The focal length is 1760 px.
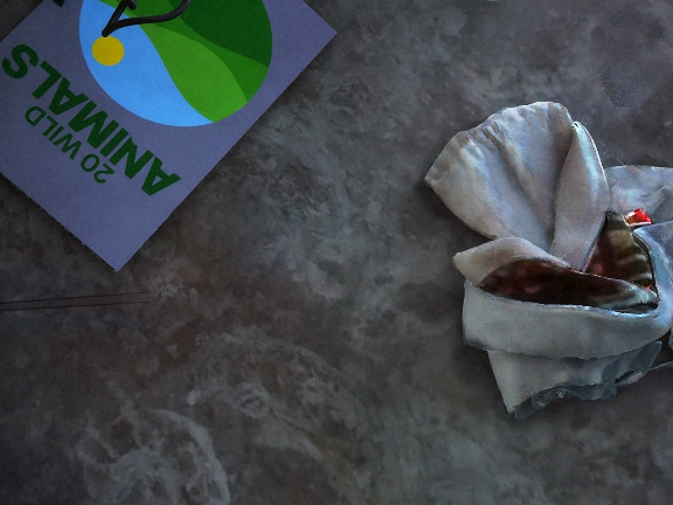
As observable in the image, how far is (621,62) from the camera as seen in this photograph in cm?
125.3

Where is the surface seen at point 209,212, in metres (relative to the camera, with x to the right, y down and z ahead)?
(-0.082, -0.026, 1.139)

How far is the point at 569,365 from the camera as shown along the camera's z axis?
110.9 centimetres

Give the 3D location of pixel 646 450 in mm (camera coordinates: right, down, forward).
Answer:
(209, 134, 1182)

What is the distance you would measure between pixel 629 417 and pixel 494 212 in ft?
0.551

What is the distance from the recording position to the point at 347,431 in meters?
1.127

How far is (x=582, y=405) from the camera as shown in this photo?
46.35 inches

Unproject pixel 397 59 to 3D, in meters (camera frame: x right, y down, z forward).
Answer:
(0.042, -0.133, 1.204)

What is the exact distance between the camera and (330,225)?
45.66 inches

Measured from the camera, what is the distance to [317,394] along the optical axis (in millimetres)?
1128

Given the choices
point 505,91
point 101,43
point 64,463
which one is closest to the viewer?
point 64,463

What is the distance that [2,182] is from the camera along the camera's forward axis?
3.630ft

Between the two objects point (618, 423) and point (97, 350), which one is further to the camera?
point (618, 423)

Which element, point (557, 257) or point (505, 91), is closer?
point (557, 257)

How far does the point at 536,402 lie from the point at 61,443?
30.4 centimetres

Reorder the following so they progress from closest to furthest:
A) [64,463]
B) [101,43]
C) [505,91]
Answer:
1. [64,463]
2. [101,43]
3. [505,91]

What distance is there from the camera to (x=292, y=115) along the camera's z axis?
3.846ft

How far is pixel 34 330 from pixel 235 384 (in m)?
0.130

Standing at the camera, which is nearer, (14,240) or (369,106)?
(14,240)

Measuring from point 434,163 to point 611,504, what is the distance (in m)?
0.257

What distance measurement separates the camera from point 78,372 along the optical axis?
1089 mm

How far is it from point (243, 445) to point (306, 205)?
16.6 cm

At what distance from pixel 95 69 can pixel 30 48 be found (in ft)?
0.140
